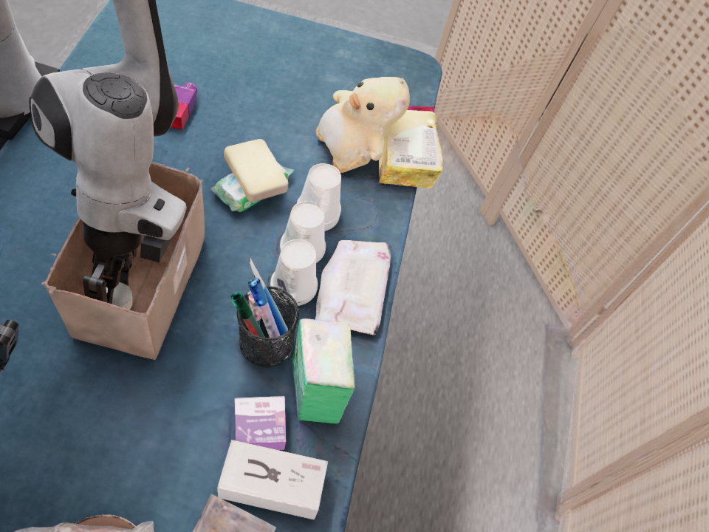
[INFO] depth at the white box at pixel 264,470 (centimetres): 84
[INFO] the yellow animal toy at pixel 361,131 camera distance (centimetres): 114
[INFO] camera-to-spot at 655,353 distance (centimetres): 143
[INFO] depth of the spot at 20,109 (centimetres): 113
